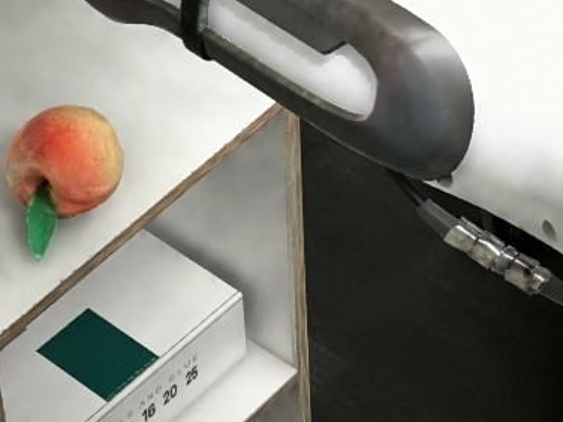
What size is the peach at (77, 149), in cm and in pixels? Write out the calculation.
True span: about 7.7 cm
Opposite edges: (21, 201), (109, 122)
Apparent span = sqrt((109 - 21)^2 + (201 - 122)^2) = 118 px
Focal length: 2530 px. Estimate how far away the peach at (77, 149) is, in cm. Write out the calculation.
Depth = focal length * true span / apparent span = 2530 * 7.7 / 118 = 165.1 cm
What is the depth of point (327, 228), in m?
3.136
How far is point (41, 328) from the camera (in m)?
1.901
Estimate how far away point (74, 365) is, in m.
1.872
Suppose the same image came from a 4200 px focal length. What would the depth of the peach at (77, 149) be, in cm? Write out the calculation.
Depth = focal length * true span / apparent span = 4200 * 7.7 / 118 = 274.1 cm
